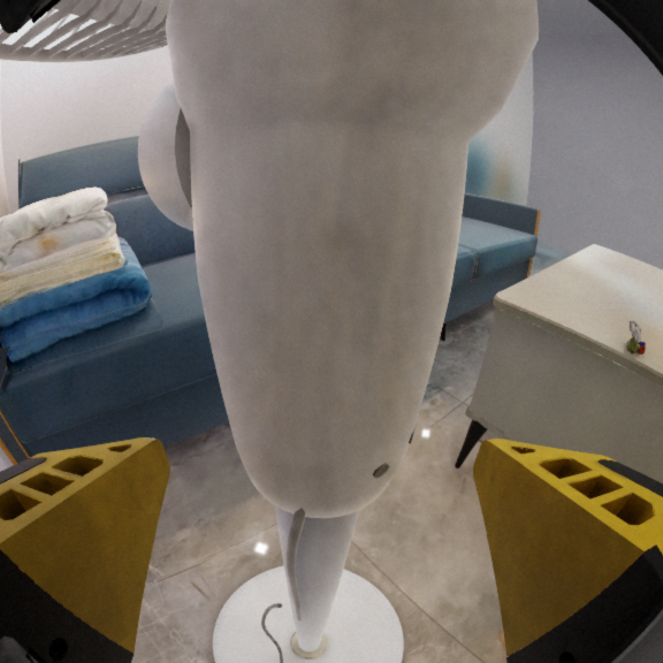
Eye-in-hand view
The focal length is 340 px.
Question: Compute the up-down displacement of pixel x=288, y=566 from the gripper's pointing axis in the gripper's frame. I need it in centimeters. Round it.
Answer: That's 8 centimetres down, gripper frame.

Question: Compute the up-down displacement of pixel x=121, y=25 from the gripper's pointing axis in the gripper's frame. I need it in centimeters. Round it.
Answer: That's 13 centimetres up, gripper frame.

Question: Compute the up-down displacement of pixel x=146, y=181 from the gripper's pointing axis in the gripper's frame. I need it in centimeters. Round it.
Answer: That's 8 centimetres up, gripper frame.

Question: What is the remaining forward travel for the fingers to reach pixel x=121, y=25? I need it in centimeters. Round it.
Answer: Roughly 3 centimetres.

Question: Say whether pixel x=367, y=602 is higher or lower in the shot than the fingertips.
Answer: In the shot, pixel x=367, y=602 appears lower than the fingertips.

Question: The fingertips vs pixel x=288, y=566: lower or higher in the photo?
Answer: In the photo, the fingertips appear higher than pixel x=288, y=566.

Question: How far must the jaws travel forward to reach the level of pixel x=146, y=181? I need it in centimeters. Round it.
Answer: About 2 centimetres along the axis.

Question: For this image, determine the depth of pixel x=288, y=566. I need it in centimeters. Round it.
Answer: Pixel x=288, y=566 sits about 13 centimetres away.

